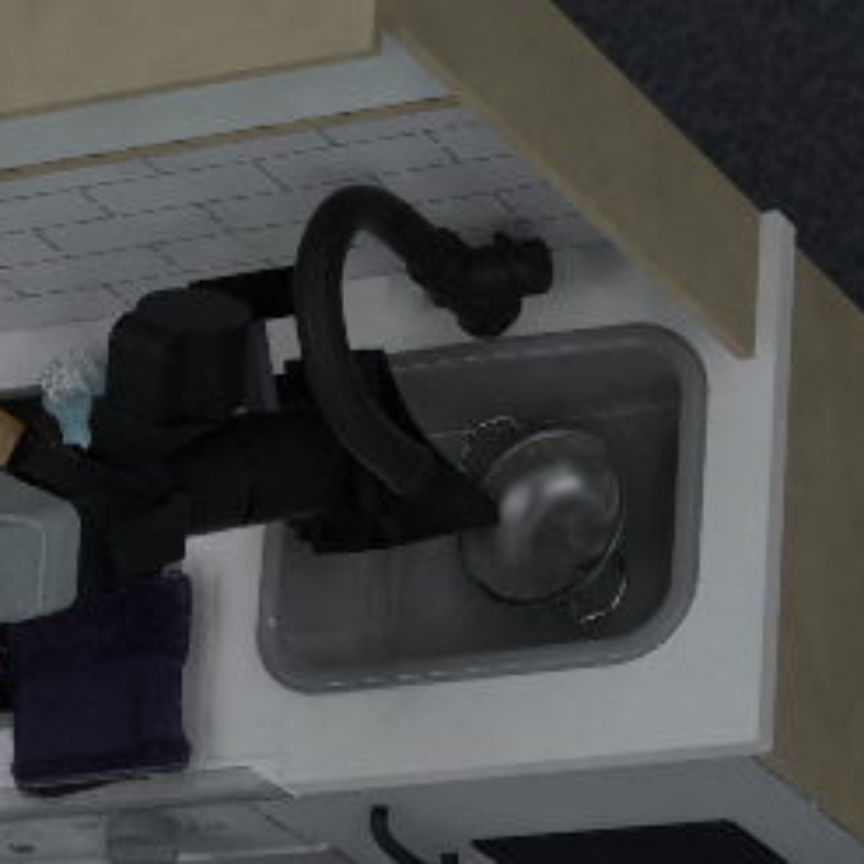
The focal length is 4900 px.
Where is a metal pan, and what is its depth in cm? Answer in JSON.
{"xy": [550, 522], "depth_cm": 252.2}
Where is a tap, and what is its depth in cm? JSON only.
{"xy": [522, 264], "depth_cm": 246.2}
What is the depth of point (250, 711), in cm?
251.6
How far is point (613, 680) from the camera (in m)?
2.41
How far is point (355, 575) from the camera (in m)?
2.57
